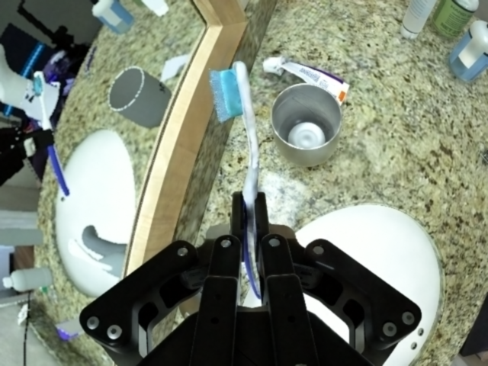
- axial distance tip to the grey metal cup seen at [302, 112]: 21.2 centimeters
- fingertips to the blue soap bottle seen at [461, 64] along approach axis: 19.6 centimeters
- the grey metal cup left/right of gripper: right
- the blue soap bottle seen at [461, 64] left/right of gripper: right
